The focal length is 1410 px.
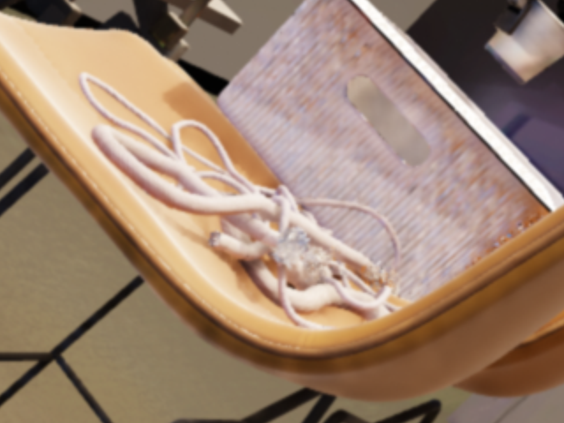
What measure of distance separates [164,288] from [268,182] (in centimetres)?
40.3

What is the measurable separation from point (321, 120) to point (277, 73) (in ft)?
0.20

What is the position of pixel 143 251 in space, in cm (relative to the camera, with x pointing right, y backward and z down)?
(-8.2, -83.1, 2.3)

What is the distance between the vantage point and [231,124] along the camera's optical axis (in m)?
1.26

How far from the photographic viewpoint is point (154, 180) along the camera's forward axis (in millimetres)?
953

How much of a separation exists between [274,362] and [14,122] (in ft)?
0.72

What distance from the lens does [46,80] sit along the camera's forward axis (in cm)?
103.0

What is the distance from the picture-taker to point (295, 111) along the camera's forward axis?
1286 mm

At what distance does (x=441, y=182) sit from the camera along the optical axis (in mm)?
1239

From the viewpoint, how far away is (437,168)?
4.071 feet

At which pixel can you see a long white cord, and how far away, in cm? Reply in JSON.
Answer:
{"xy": [233, 173], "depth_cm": 116.3}

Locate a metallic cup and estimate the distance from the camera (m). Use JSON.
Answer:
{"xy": [526, 59], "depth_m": 1.393}

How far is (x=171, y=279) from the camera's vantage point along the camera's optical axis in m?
0.83

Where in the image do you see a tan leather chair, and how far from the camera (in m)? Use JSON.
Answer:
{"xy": [538, 261], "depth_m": 0.792}

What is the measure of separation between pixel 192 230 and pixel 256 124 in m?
0.30

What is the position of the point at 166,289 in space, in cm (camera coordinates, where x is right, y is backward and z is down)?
(-6.8, -83.1, 4.6)

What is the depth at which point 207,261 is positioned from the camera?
0.98 meters

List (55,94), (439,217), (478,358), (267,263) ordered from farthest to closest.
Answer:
(439,217)
(267,263)
(55,94)
(478,358)

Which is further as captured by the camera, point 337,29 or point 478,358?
point 337,29

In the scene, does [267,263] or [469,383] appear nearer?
[267,263]
